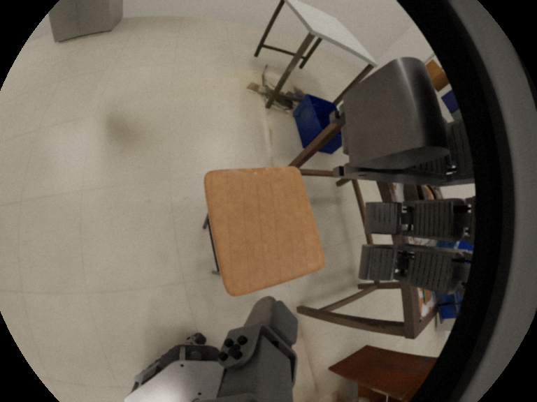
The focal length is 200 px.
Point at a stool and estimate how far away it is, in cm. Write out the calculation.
Position in the image: (284, 241)
Opposite edges: (244, 168), (273, 286)
Apparent size = sqrt((273 - 244)^2 + (286 - 168)^2) = 122 px
True size ≈ 34.9 cm
Distance = focal length * true size / apparent size = 200 * 34.9 / 122 = 57.2 cm
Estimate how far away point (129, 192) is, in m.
0.966
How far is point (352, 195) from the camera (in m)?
1.635
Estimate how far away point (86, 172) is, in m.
0.873
